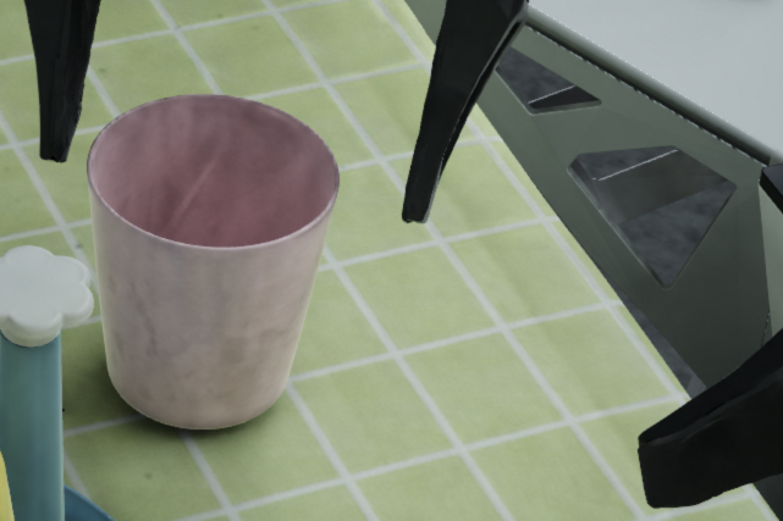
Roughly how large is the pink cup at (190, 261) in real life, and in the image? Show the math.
Physical span ~ 10.2 cm
Endpoints: (151, 418), (232, 96)
Apparent span = sqrt((232 - 151)**2 + (418 - 96)**2) = 332 px
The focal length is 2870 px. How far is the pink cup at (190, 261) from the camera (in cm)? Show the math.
Distance from the camera = focal length * physical span / apparent span = 2870 * 10.2 / 332 = 88.2 cm
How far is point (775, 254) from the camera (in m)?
1.027
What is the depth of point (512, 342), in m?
0.936
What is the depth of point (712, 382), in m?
1.226
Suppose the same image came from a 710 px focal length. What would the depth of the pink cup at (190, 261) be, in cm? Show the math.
Distance from the camera = focal length * physical span / apparent span = 710 * 10.2 / 332 = 21.8 cm
